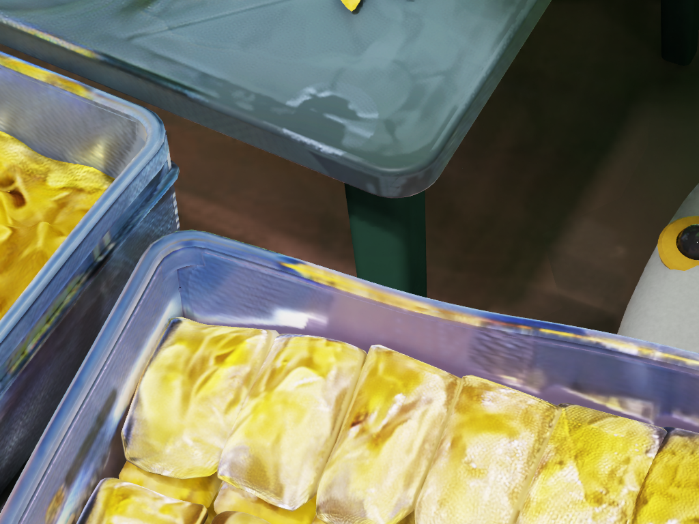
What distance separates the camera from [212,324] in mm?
1800

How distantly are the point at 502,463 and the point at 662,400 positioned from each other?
136 mm

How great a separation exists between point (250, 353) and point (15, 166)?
375mm

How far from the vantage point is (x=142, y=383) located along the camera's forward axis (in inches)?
67.81

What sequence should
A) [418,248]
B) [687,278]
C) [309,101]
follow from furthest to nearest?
1. [687,278]
2. [418,248]
3. [309,101]

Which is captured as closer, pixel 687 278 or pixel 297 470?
pixel 297 470

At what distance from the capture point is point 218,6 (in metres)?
1.913

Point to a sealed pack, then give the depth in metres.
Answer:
[296, 374], 1.713 metres

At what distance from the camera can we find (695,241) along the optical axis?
86.60 inches

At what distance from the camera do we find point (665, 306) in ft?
7.141

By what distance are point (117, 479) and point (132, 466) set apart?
0.048m

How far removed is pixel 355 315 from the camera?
1.729 metres

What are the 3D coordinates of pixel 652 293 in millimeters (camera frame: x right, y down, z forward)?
(301, 32, 2195)

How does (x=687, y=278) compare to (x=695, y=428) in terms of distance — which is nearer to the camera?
(x=695, y=428)

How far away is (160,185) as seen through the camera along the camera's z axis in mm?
1902

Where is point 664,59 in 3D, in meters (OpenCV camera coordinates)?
(0.387, -0.249, 2.714)

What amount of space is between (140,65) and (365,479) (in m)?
0.440

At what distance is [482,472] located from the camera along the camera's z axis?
1.650m
